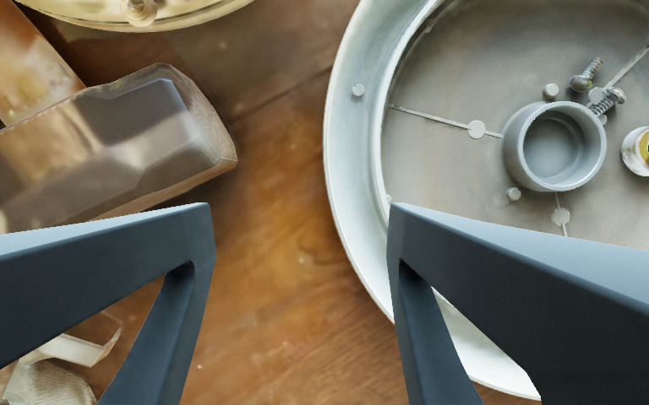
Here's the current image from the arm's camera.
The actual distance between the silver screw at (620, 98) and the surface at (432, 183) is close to 8 centimeters.
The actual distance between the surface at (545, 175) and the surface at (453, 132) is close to 5 centimeters.
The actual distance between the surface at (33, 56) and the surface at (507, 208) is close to 20 centimeters.
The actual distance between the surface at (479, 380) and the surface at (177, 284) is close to 12 centimeters.
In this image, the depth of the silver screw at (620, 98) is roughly 17 centimeters.
